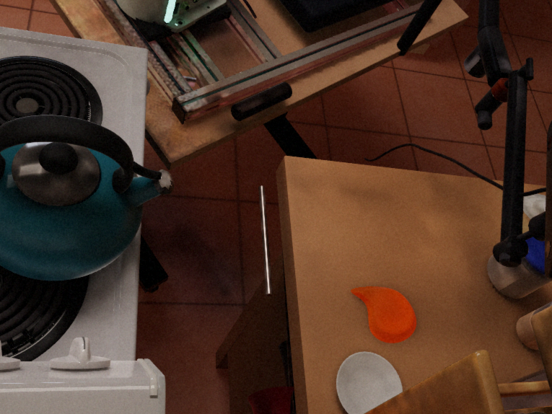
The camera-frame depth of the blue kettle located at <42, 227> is 654 mm.
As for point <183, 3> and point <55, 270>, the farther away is point <183, 3>.
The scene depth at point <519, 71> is 751 mm.
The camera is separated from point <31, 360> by 682 mm.
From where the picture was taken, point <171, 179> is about 718 mm away.
